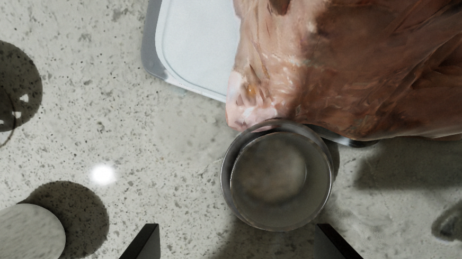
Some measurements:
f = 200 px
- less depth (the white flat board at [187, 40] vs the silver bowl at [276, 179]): the white flat board
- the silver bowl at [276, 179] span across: 0.112 metres
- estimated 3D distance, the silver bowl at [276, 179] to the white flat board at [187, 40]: 0.197 metres
